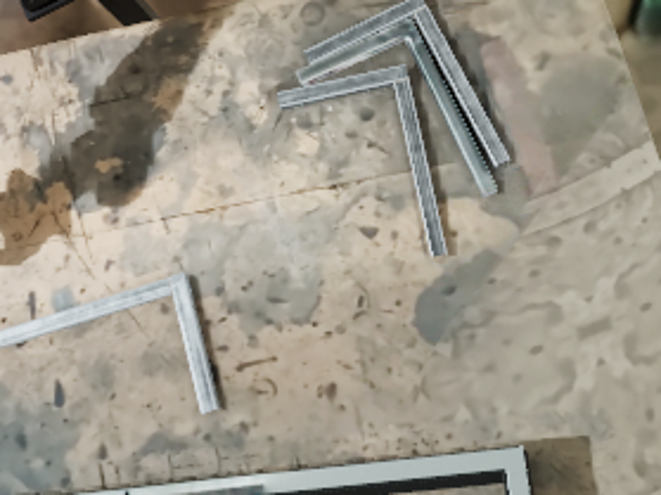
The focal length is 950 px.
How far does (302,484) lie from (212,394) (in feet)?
0.578

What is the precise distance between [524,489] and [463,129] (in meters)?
0.426

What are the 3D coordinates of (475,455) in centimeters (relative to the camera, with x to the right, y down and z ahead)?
(15.5, 22.1, 105.1)

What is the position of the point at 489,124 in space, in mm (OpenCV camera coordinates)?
(199, -154, 1175)

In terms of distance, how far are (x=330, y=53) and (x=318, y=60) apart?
0.059 ft

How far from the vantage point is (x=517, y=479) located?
1042 millimetres

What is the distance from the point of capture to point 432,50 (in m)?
1.208

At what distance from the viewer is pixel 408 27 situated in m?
1.204

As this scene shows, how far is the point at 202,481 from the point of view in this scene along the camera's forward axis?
1089 mm

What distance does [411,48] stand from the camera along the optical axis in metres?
1.200

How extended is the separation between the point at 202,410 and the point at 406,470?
0.269 m

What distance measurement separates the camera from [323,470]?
1.072 meters

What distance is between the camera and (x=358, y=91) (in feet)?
3.968

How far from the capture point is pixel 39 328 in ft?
4.012
